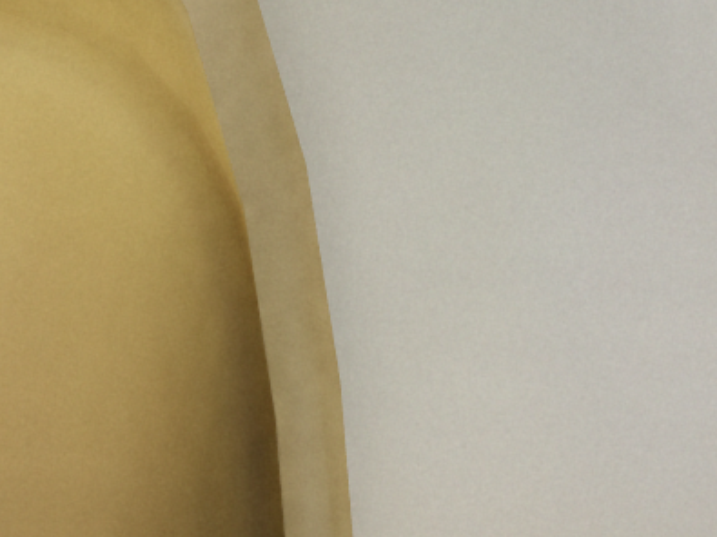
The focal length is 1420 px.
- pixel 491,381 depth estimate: 10.8 cm.
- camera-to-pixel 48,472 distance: 10.3 cm.
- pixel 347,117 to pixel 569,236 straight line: 1.9 cm.
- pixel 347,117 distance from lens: 10.8 cm.
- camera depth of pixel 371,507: 11.0 cm.
